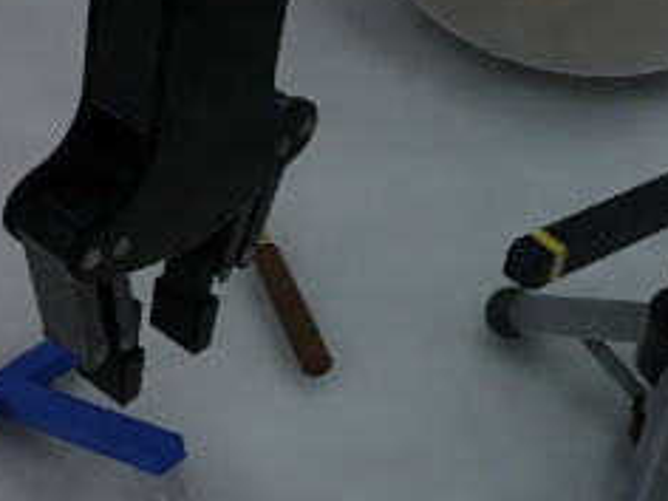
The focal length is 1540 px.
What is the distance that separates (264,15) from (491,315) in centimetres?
21.2

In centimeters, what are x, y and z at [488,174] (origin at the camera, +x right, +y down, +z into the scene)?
(6.3, -3.1, 63.7)

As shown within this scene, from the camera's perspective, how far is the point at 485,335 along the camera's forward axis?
555mm

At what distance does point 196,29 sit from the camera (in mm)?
341

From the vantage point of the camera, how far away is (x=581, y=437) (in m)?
0.52

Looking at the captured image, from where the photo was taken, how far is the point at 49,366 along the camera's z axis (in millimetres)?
501

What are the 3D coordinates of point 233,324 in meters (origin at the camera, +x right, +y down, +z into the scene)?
(-0.035, 0.026, 0.545)

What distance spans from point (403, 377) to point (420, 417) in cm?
2.0

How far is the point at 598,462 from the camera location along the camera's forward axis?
1.668ft

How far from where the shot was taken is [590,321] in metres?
0.51

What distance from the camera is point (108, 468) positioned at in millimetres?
483

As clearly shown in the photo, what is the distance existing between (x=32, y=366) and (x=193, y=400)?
54mm

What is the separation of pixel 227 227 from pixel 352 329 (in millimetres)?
144

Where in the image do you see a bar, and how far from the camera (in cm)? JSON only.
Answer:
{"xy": [604, 230], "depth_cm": 39.6}

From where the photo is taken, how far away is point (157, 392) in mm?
513

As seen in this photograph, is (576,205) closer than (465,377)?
No

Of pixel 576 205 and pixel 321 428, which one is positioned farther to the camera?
pixel 576 205
